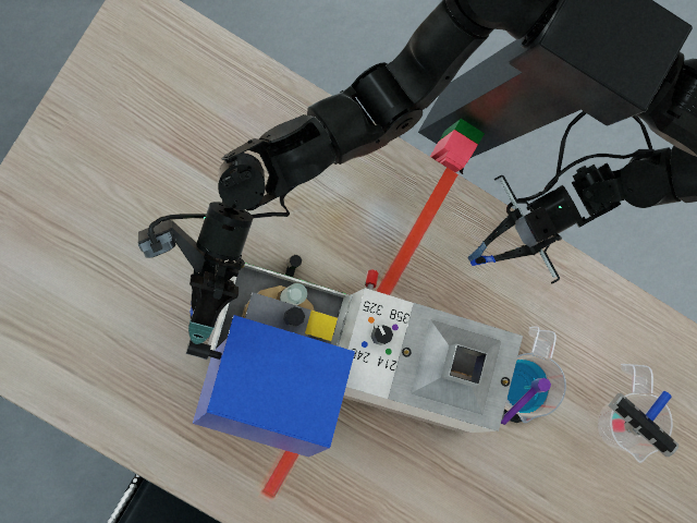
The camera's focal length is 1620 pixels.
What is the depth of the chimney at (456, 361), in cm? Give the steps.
True size ≈ 13.5 cm
Opposite edges: (441, 414), (469, 319)
Size in the image = √((469 − 441)² + (414 − 319)²) = 99 px
Depth = focal length × true size / size in the image = 1620 × 13.5 / 99 = 220.9 cm
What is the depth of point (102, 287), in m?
2.262
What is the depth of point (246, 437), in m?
2.152
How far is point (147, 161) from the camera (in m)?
2.296
